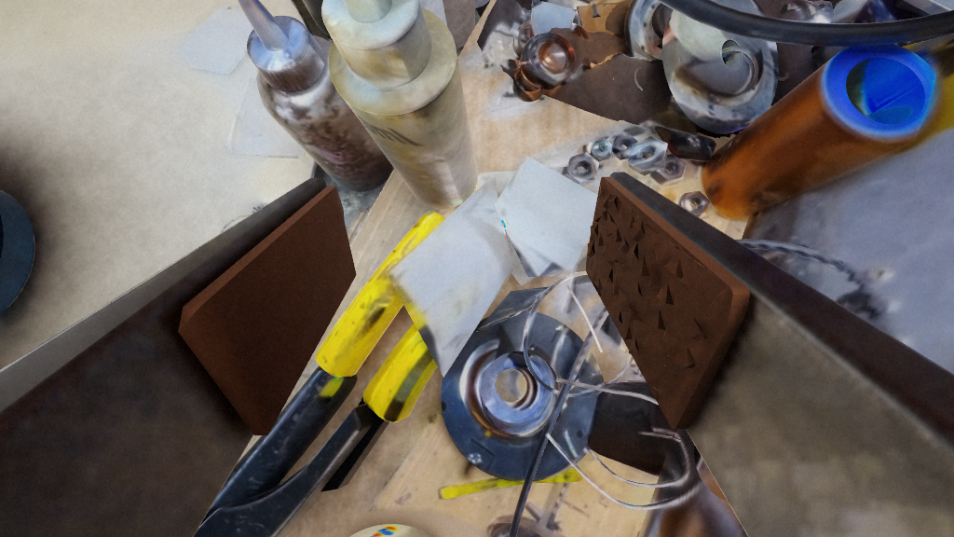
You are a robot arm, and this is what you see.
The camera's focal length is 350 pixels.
In 3D, how far are the fingertips from the pale grey sheet at (539, 230), in metres? Reply in plain English.
0.118m, roughly.
The point at (182, 52) — how much sideways and how much up or down to line up, in metres? Reply in plain English.
0.220m to the left and 0.043m up, roughly.
How much do the fingers need to go left or right to get in line with the yellowish-brown glue bottle at (415, 140), in metres? Reply in plain English.
Estimate: 0.021m to the left.
Please say distance from gripper finger tip until the nut at (673, 167). In metres, please. Reply in plain English.
Something like 0.188m.
